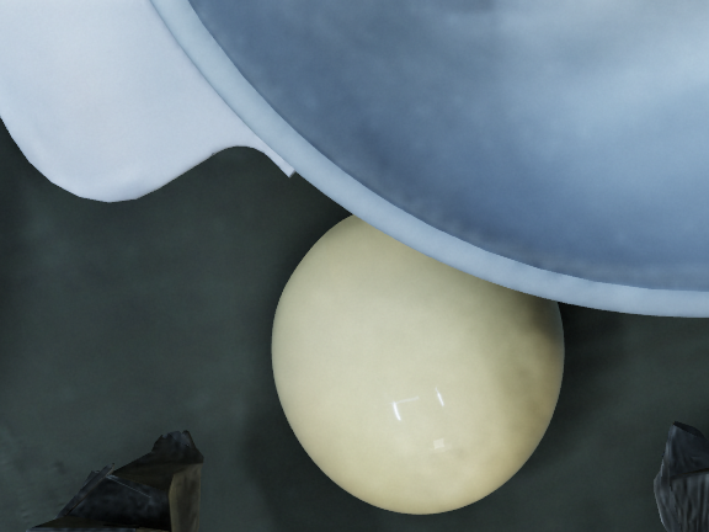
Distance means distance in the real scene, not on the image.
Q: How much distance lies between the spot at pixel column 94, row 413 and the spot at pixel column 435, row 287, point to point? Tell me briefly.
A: Around 2.5 inches, point to point.
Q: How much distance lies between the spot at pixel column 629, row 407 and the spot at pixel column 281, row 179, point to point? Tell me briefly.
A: Around 2.5 inches, point to point.
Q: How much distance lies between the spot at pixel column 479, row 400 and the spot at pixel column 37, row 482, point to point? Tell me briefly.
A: Around 3.1 inches, point to point.
